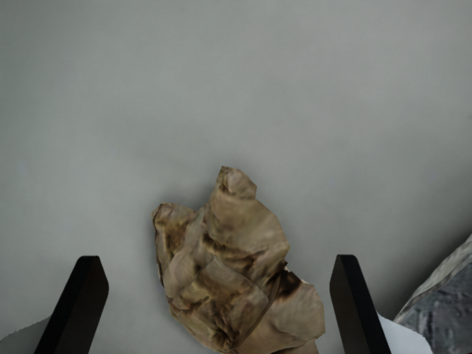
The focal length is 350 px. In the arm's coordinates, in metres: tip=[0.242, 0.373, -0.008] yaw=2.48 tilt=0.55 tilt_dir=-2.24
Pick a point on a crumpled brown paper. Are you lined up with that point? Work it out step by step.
Crumpled brown paper: at (246, 265)
Where the gripper would land: (222, 225)
Error right in the picture ≈ 0.012 m
Error up in the picture ≈ -0.021 m
Picture right, in the arm's axes = (cos(yaw), sin(yaw)) = (cos(2.48), sin(2.48)) = (-0.789, 0.614)
Picture up, in the arm's axes = (-sin(yaw), cos(yaw)) = (-0.614, -0.789)
Move = error right × picture right + error up × picture up = 0.012 × (-0.789, 0.614) + (-0.021) × (-0.614, -0.789) = (0.003, 0.024) m
New position = tip + move = (0.242, 0.373) + (0.003, 0.024) = (0.245, 0.397) m
Length of the move = √(0.003² + 0.024²) = 0.024 m
Lined up (within 0.02 m)? 0.024 ≥ 0.02, so no
